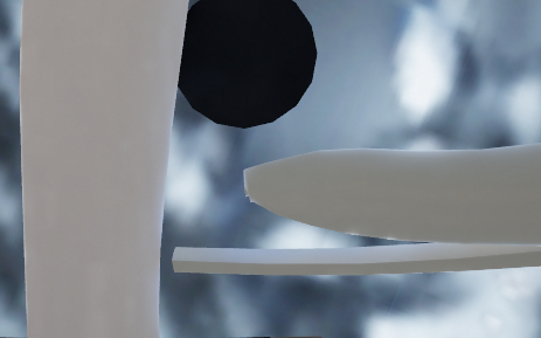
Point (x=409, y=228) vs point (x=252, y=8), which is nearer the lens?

point (x=409, y=228)

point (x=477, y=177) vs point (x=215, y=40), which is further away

point (x=215, y=40)

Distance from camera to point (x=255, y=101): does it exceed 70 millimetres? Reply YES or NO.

YES

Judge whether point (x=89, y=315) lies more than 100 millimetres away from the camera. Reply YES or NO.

NO

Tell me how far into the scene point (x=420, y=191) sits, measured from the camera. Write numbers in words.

sixty-three millimetres

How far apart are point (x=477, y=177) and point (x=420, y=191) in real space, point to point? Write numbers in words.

six millimetres

